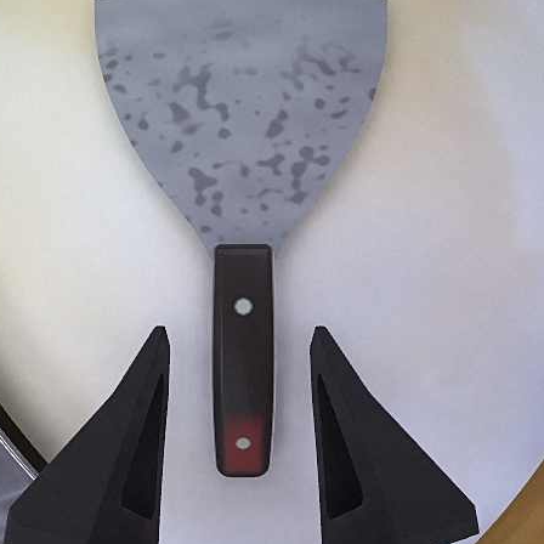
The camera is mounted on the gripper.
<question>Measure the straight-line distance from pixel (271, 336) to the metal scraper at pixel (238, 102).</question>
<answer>3.5 in</answer>
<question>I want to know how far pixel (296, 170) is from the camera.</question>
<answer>5.2 in</answer>
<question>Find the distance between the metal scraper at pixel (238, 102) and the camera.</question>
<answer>5.0 in</answer>
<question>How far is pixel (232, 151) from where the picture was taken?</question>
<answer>5.1 in</answer>
